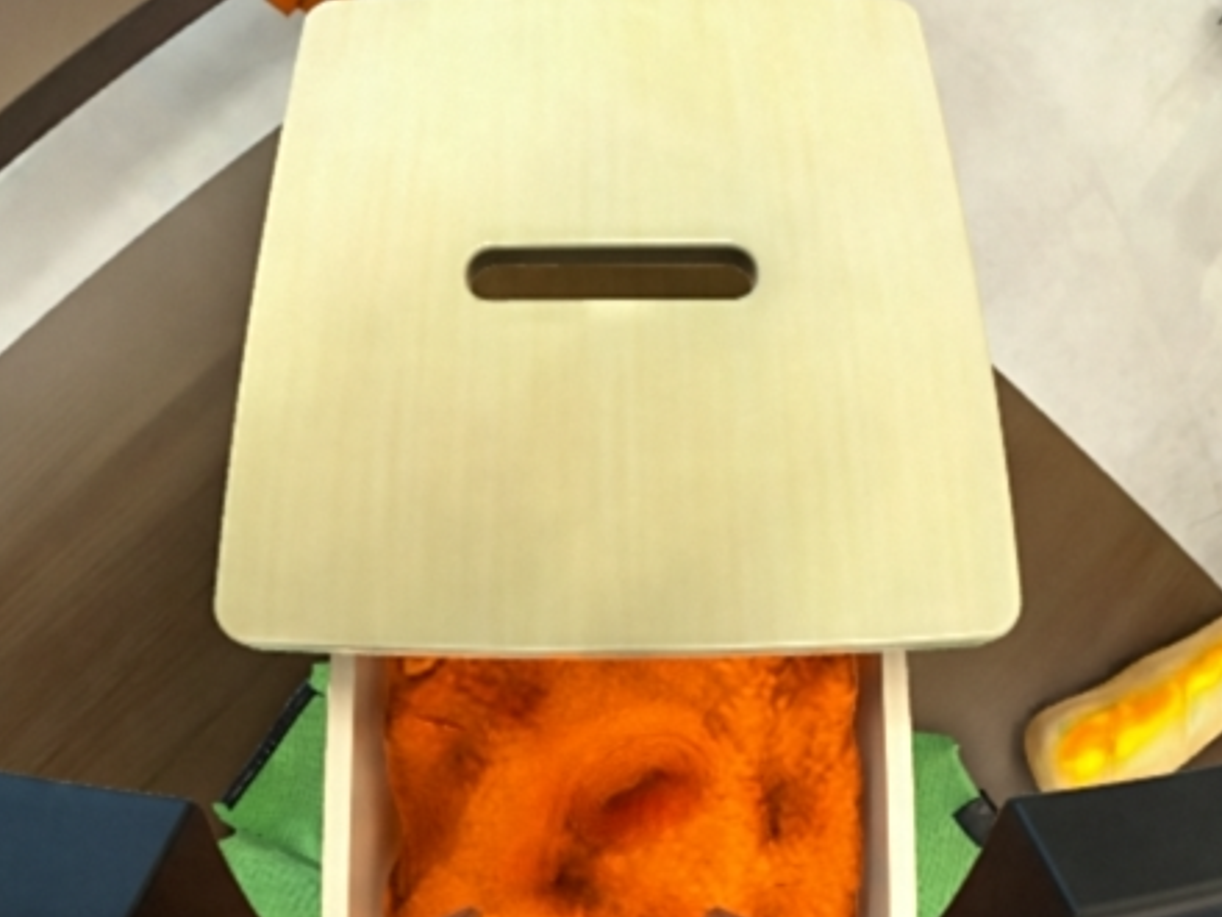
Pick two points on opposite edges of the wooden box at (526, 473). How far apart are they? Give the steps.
True size: about 14.8 cm
Edges: (228, 470), (1007, 478)
Size in the image = sqrt((1007 - 228)^2 + (478 - 470)^2) = 779 px
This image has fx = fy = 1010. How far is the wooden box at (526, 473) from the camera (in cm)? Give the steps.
Distance from the camera = focal length * true size / size in the image = 1010 * 14.8 / 779 = 19.2 cm
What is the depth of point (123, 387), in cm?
31.2
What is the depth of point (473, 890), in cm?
18.4
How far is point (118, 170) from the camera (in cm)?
119.6
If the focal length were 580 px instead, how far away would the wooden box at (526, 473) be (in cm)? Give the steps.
Distance from the camera = focal length * true size / size in the image = 580 * 14.8 / 779 = 11.0 cm
